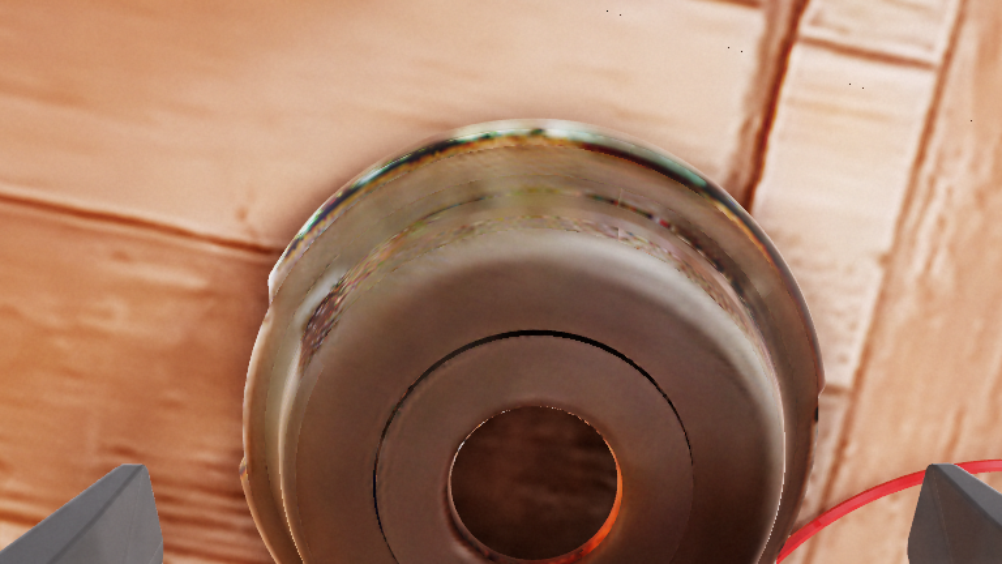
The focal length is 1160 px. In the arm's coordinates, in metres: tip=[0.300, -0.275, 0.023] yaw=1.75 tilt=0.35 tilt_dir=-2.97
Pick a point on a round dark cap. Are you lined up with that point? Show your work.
Round dark cap: at (685, 273)
Going straight down, the gripper lands at: (526, 391)
Error right in the image ≈ 0.019 m
Error up in the image ≈ 0.025 m
Image right, in the arm's axes = (cos(yaw), sin(yaw)) = (cos(1.75), sin(1.75)) = (-0.178, 0.984)
Image up, in the arm's axes = (-sin(yaw), cos(yaw)) = (-0.984, -0.178)
Move = error right · image right + error up · image up = 0.019 · (-0.178, 0.984) + 0.025 · (-0.984, -0.178) = (-0.028, 0.014) m
New position = tip + move = (0.300, -0.275) + (-0.028, 0.014) = (0.272, -0.261) m
Distance to move = √((-0.028)² + 0.014²) = 0.031 m
Lined up (within 0.02 m)? 0.031 ≥ 0.02, so no
